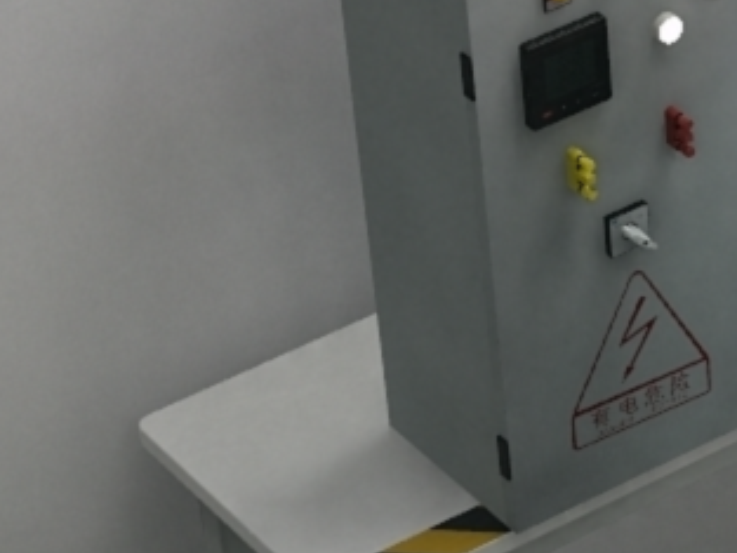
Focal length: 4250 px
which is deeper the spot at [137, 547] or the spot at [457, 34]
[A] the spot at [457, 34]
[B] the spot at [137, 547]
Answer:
B
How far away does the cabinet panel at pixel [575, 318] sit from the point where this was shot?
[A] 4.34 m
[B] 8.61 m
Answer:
A
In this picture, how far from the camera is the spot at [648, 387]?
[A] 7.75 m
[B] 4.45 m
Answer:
B
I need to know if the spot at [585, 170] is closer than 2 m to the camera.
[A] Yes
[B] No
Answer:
B
